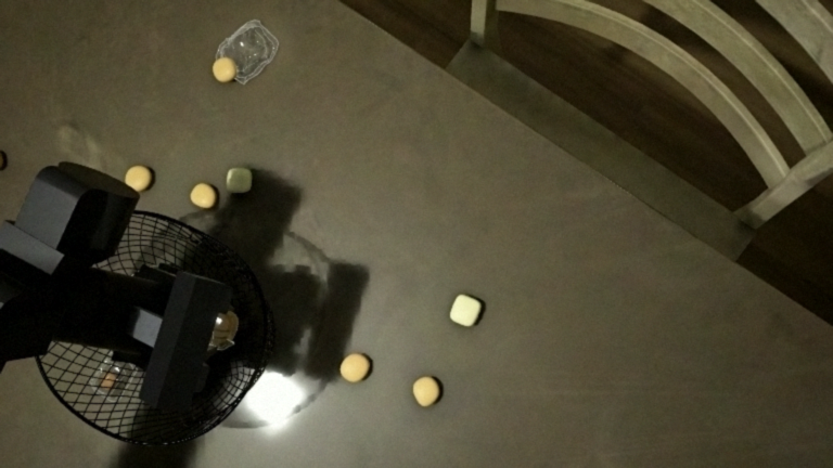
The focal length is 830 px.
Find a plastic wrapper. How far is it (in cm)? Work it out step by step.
Position in the image: (244, 52)
Edges: (232, 34), (264, 67)
Size in the image = √((264 − 232)² + (67 − 34)²) = 46 px
Physical size ≈ 4.3 cm
Depth = focal length × physical size ÷ size in the image = 830 × 4.3 ÷ 46 = 77.6 cm
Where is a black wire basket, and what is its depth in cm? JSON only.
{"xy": [127, 440], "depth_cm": 63.1}
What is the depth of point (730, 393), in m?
0.679
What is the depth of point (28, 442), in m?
0.756
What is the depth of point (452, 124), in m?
0.742
